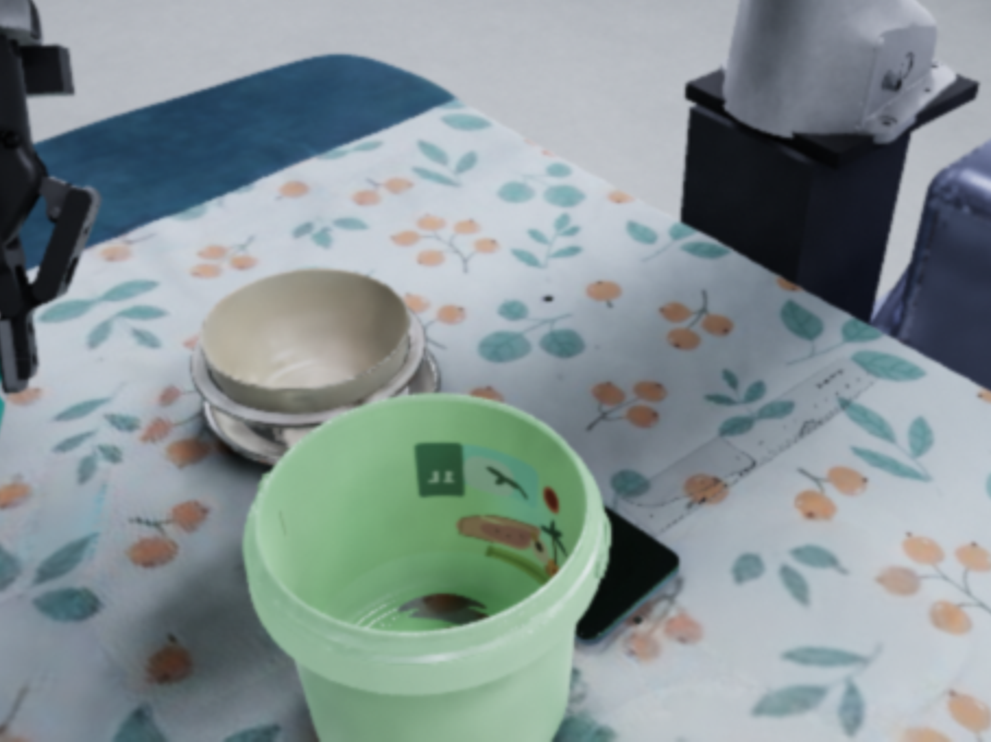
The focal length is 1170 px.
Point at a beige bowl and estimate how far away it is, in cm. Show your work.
Position in the image: (321, 356)
Endpoints: (198, 340), (407, 340)
Size in the image = 407 − 198 = 209 px
Physical size ≈ 11.6 cm
Depth = focal length × physical size ÷ size in the image = 1170 × 11.6 ÷ 209 = 64.9 cm
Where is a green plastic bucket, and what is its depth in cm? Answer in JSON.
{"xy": [343, 529], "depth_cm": 54.4}
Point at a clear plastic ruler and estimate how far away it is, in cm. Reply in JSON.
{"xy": [649, 509], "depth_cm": 63.7}
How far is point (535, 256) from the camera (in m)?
0.832
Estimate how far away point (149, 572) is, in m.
0.599
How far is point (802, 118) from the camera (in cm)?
96.1
